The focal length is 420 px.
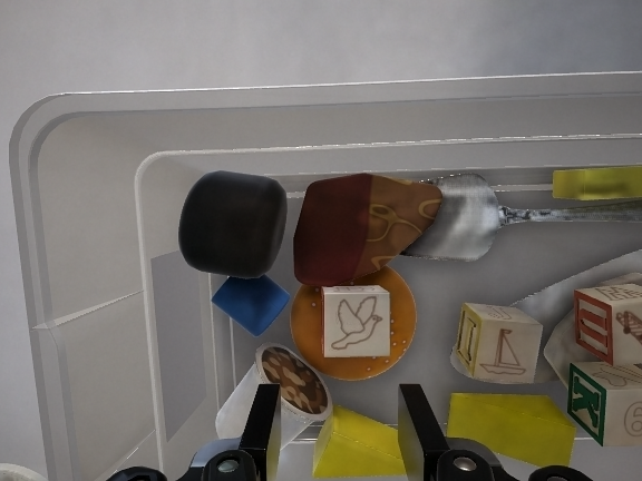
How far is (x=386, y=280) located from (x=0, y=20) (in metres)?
0.250

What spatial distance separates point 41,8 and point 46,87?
41 millimetres

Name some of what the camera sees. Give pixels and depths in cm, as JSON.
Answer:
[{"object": "metal utensil", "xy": [464, 235], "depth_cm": 22.4}, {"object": "yellow brick", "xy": [590, 179], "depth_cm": 19.2}, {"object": "black toy", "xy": [239, 237], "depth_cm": 17.9}, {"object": "brown toy steak", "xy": [340, 225], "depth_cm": 21.4}, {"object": "wooden letter block", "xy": [635, 331], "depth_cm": 18.8}]

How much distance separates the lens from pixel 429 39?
220 millimetres

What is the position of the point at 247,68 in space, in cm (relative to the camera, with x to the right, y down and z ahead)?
(-3.9, -9.3, 22.5)

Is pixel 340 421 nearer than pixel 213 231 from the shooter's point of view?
No

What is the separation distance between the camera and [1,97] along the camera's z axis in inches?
9.08

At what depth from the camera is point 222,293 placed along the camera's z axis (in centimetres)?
20.5

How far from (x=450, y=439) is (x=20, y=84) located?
0.271m

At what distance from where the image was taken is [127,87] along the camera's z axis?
22.8cm

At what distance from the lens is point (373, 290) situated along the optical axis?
0.651 ft

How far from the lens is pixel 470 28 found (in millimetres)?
219

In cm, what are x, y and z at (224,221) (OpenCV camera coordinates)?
(-4.1, -0.8, 17.9)

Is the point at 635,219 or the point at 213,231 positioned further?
the point at 635,219

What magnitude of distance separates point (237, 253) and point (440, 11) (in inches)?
6.50

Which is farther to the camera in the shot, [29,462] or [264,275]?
[29,462]

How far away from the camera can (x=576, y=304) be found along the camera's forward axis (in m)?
0.214

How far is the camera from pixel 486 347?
0.660 feet
